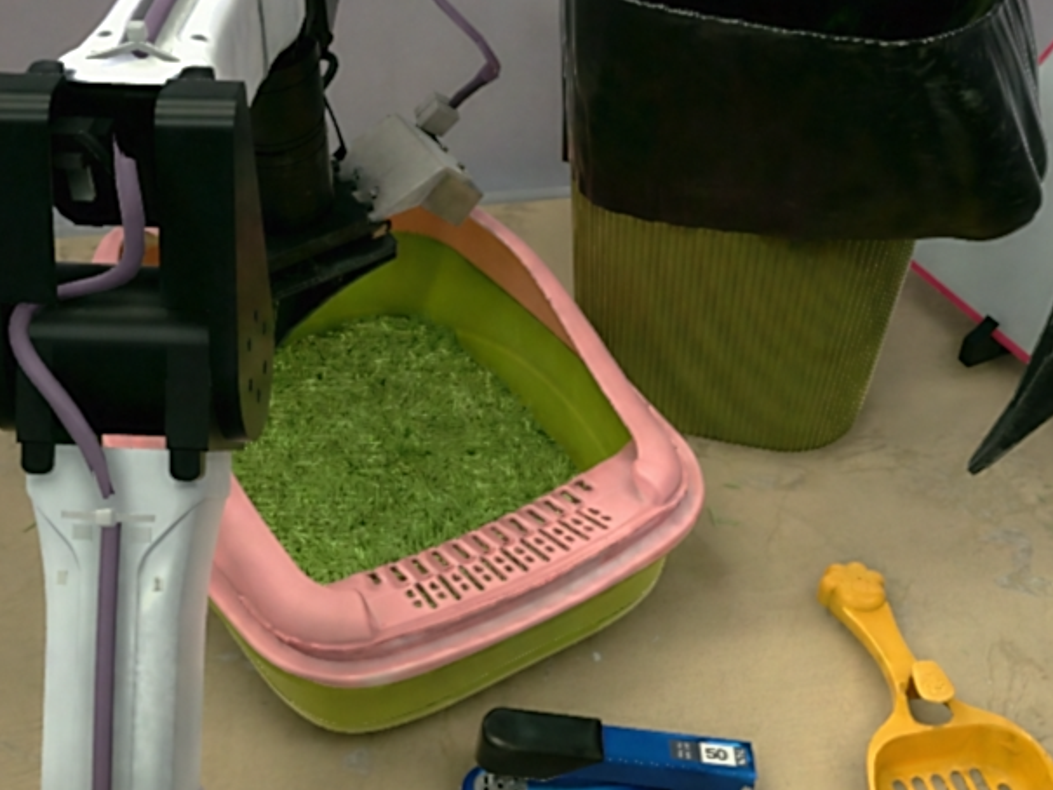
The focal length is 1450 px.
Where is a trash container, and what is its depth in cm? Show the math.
Location: (886, 46)
Endpoints: (560, 48), (1037, 48)
Span in the image = 1037 - 560 = 477 px
Real span: about 25.9 cm
Distance = focal length * real span / span in the image = 1450 * 25.9 / 477 = 78.7 cm
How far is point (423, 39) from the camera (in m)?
1.096
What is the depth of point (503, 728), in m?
0.719
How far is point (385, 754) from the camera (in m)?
0.781
